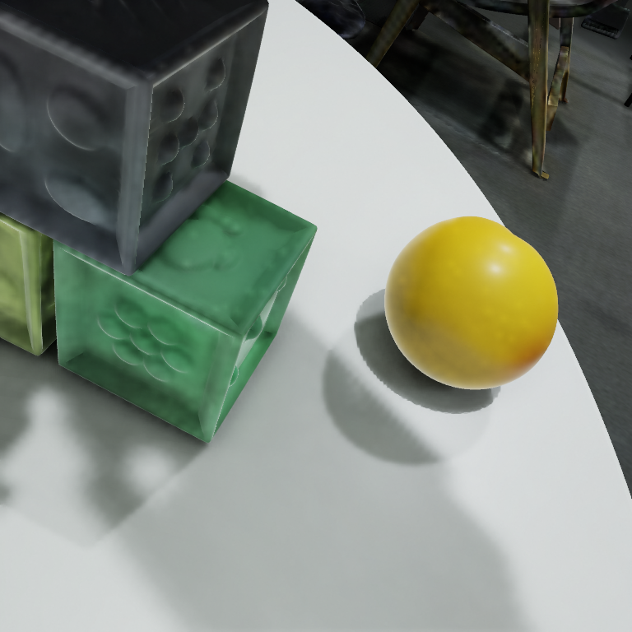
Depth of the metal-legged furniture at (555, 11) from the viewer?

170.1 centimeters.

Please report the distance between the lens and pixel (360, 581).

17.1 centimeters.

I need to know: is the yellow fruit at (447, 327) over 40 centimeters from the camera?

Nope.

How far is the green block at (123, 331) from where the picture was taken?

16.8 centimeters.

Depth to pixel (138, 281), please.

14.8 centimeters.

